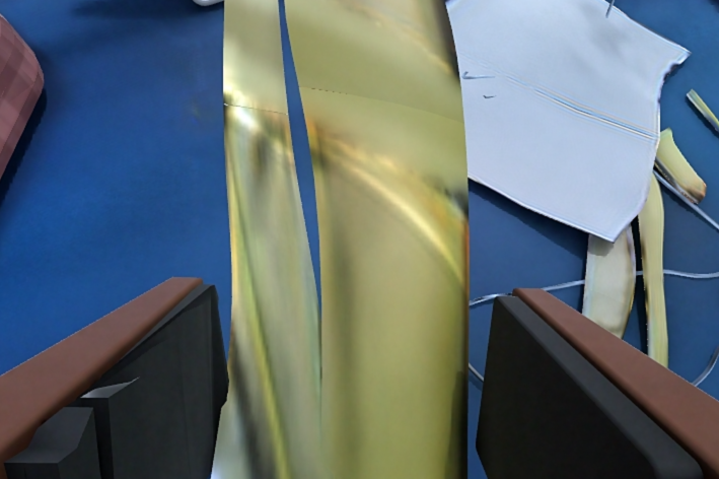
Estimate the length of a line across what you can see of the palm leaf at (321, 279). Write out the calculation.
True size ≈ 4.0 cm
Opposite edges: (232, 279), (469, 279)
Size in pixels = 469 - 232 = 237 px
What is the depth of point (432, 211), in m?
0.075
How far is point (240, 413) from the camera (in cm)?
6.2
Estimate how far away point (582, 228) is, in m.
0.229
